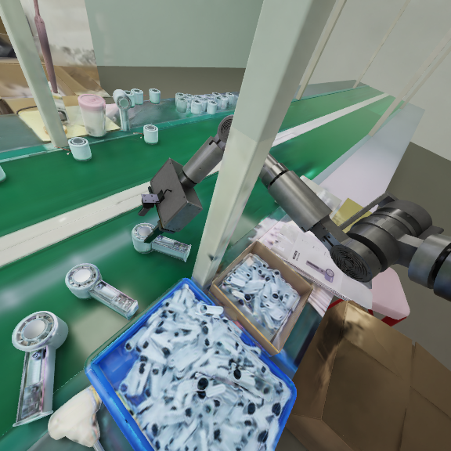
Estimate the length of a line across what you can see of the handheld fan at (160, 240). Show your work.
Physical span ~ 14.7 cm
Edges: (132, 235), (190, 247)
Span in the image = sqrt((190 - 132)**2 + (247 - 235)**2) = 59 px
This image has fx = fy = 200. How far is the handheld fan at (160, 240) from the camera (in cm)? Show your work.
Depth = focal length * physical span / span in the image = 200 * 14.7 / 59 = 49.8 cm
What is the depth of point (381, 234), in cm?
30.7
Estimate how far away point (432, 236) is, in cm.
26.9
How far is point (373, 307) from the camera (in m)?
0.982
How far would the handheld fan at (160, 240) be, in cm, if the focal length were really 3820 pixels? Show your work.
Depth = focal length * physical span / span in the image = 3820 * 14.7 / 59 = 951.8 cm
